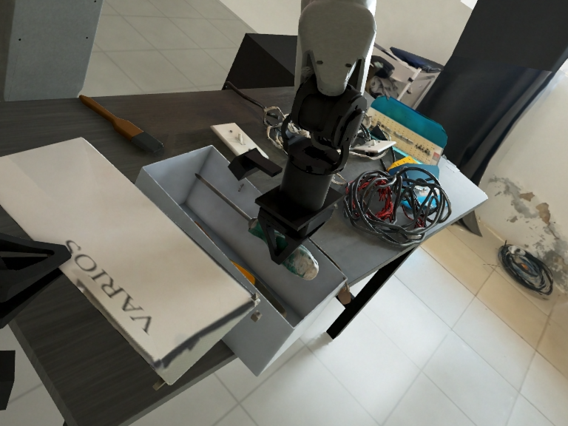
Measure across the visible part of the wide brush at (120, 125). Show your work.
Physical size ~ 16.9 cm
Endpoints: (81, 101), (159, 150)
Apparent size = sqrt((159 - 81)**2 + (150 - 101)**2) = 92 px
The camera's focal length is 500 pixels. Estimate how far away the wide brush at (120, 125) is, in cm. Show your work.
Distance from the camera = focal length * physical size / apparent size = 500 * 16.9 / 92 = 91.8 cm
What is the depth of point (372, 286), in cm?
162.5
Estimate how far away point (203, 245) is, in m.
0.628
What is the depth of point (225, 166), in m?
0.753
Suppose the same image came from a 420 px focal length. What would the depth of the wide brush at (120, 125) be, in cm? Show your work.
Distance from the camera = focal length * physical size / apparent size = 420 * 16.9 / 92 = 77.2 cm
